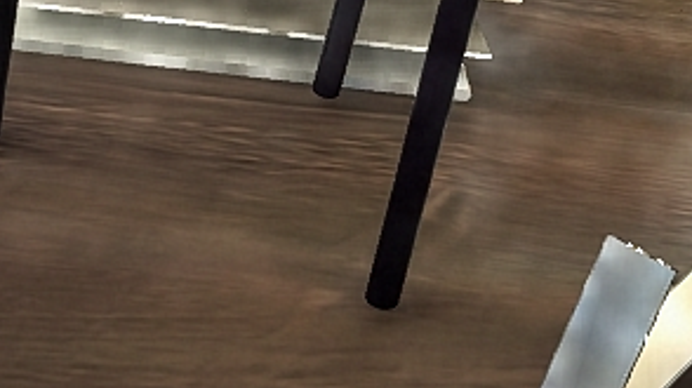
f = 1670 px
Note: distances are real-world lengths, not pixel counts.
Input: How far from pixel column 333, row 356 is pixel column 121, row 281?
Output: about 4 cm
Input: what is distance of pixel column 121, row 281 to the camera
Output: about 34 cm
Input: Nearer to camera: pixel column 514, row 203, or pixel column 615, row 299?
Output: pixel column 615, row 299
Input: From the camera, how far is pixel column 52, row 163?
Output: about 37 cm
